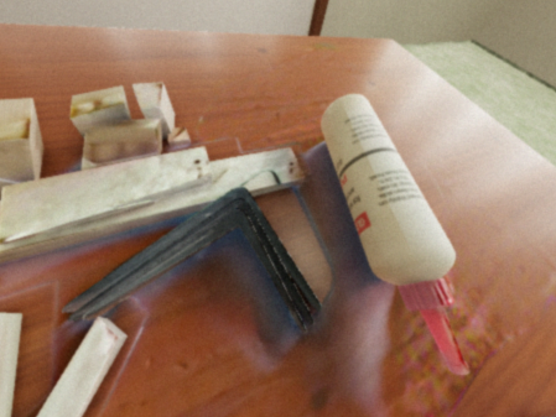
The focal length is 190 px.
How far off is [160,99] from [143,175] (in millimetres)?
81

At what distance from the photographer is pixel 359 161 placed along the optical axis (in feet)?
0.526

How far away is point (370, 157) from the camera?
0.156m

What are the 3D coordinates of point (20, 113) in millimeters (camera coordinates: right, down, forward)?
(-182, -68, 149)

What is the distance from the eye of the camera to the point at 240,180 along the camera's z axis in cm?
17.8

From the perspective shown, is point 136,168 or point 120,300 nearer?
point 120,300

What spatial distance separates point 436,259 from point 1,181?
1.006 ft

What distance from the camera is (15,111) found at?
14.9cm

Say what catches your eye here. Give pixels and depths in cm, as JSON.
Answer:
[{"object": "small wood block", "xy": [65, 415], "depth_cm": 9.6}, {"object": "white glue bottle", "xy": [379, 202], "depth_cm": 13.9}]

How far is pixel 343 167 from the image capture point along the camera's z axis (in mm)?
175

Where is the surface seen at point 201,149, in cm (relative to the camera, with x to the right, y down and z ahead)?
(-6.6, -5.3, 17.5)

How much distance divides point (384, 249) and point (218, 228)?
122 mm

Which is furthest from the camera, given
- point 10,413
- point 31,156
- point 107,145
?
point 107,145

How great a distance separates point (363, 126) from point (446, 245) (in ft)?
0.391

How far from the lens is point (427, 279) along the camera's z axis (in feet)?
0.388

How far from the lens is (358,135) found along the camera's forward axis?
0.170 m

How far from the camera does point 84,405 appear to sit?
9.9cm

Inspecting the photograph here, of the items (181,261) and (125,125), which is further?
(125,125)
